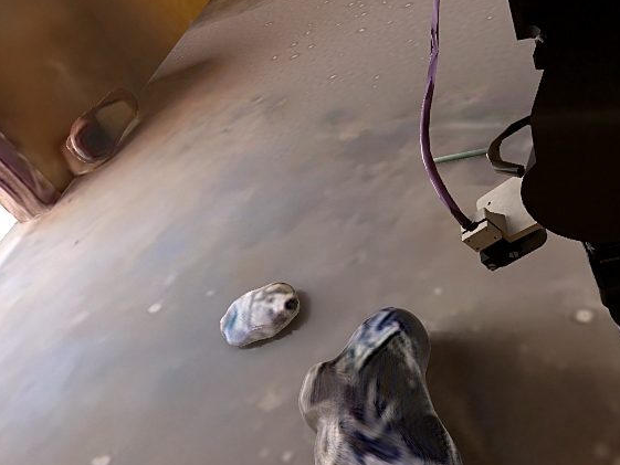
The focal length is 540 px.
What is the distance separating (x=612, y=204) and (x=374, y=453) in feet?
0.876

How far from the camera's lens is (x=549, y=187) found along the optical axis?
231 millimetres

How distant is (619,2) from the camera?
0.243m

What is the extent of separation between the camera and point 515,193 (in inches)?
14.12

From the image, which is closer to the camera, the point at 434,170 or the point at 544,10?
the point at 544,10

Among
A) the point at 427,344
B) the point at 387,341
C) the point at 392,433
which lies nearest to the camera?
the point at 392,433

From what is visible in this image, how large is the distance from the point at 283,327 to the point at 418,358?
20.9cm

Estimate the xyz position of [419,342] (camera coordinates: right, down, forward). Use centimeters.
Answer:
(10.3, 10.3, 50.3)

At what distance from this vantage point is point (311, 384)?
0.487 metres

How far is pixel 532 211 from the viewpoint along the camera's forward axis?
24.6cm

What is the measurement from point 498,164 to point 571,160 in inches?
1.82

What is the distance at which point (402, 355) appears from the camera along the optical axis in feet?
1.527

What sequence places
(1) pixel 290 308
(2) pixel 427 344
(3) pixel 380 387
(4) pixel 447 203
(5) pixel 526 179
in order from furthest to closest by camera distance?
(1) pixel 290 308
(2) pixel 427 344
(3) pixel 380 387
(4) pixel 447 203
(5) pixel 526 179

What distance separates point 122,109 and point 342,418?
1.170m

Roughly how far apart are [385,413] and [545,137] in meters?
0.283

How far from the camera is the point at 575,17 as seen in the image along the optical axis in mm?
250

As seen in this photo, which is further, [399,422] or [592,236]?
[399,422]

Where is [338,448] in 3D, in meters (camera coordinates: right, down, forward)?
(0.023, 0.170, 0.426)

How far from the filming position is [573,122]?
8.07 inches

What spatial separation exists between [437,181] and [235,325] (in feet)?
1.274

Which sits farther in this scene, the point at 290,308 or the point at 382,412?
the point at 290,308

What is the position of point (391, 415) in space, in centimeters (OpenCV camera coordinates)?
(6.5, 14.4, 42.5)

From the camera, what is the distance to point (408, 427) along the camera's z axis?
41.5 centimetres
